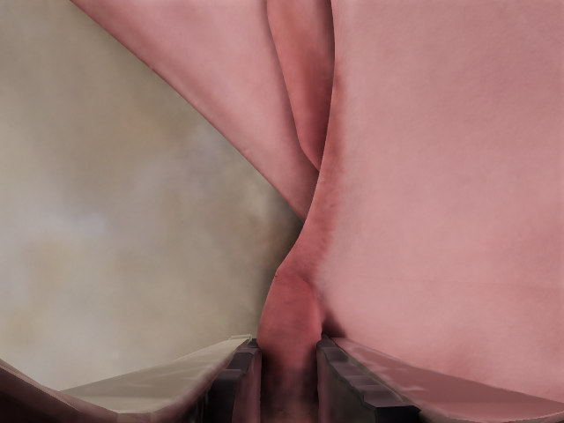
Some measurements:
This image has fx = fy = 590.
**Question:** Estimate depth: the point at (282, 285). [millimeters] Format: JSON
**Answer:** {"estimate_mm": 95}

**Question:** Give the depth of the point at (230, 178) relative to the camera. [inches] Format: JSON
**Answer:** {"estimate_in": 4.4}

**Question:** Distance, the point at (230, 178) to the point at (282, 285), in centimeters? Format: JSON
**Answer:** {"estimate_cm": 2.7}

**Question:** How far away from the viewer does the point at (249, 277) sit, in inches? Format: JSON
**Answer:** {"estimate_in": 4.5}

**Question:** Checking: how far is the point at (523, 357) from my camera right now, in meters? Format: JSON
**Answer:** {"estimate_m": 0.096}

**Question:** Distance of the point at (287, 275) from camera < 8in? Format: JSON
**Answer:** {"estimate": true}

